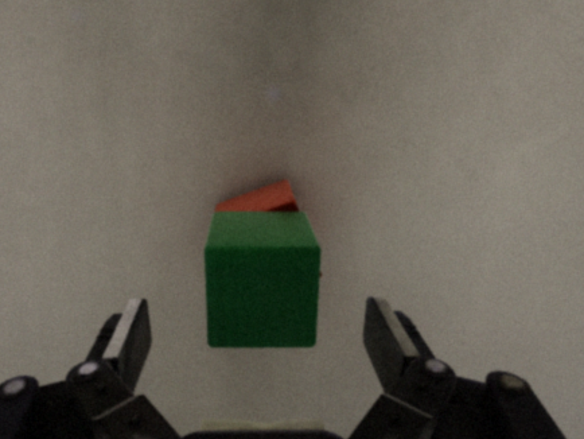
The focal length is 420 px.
(1) Quick one: depth of the red cube at (276, 195) in inches? Reply in plain English.
Solution: About 9.5 inches from the camera.
(2) Determine the lateral and vertical displacement of the end effector required to align it with the red cube at (276, 195) in the gripper frame. Report lengths in inches. Reply in plain English.
Solution: Approximately 0.5 inches to the right and 0.9 inches up.
(3) How far do I shift left or right to line up with the spot at (579, 85) in inches? Reply in plain English.
Solution: Roughly 7.7 inches to the right.
